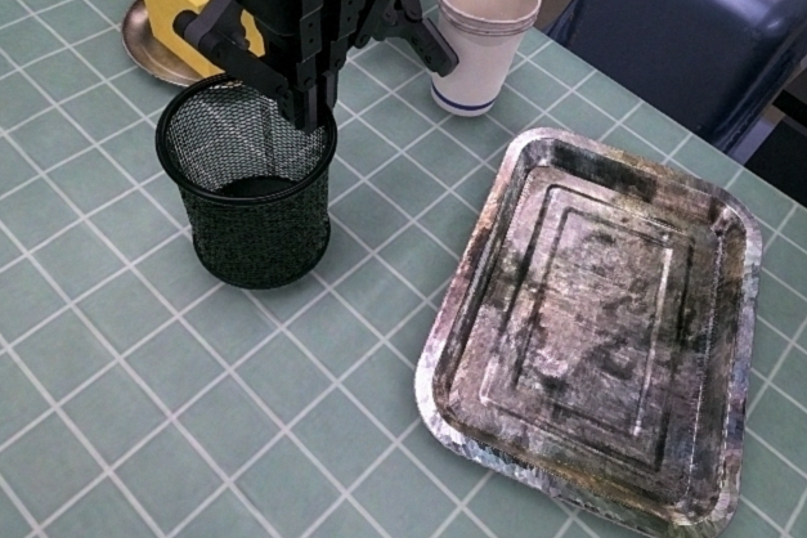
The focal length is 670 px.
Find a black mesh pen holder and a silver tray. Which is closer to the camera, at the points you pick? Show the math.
Black mesh pen holder: pixel (260, 247), depth ≈ 36.2 cm
Silver tray: pixel (572, 220), depth ≈ 47.2 cm
Comparison: 36.2 < 47.2
Answer: black mesh pen holder
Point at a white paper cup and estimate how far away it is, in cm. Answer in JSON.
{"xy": [461, 90], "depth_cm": 49.1}
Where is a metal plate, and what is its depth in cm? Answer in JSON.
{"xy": [160, 58], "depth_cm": 50.6}
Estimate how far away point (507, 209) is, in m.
0.461
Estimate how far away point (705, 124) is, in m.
0.706
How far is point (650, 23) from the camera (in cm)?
67.7
